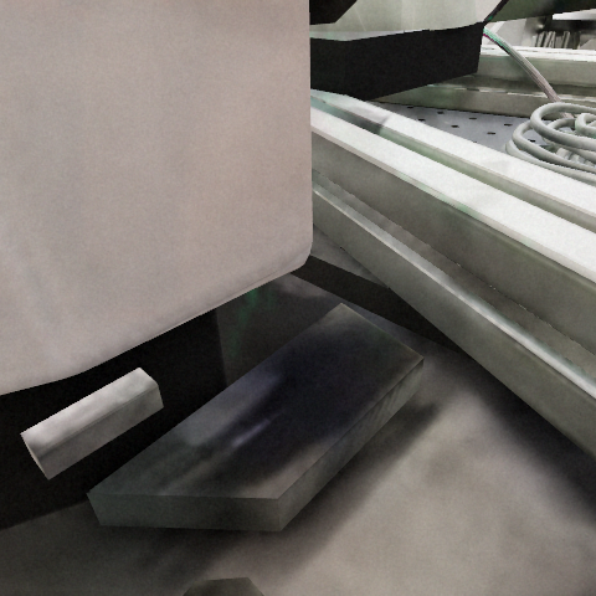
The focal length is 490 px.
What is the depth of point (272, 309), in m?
0.18
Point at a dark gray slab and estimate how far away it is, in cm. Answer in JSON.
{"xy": [234, 467], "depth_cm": 10.7}
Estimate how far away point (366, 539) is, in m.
0.11
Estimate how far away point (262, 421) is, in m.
0.12
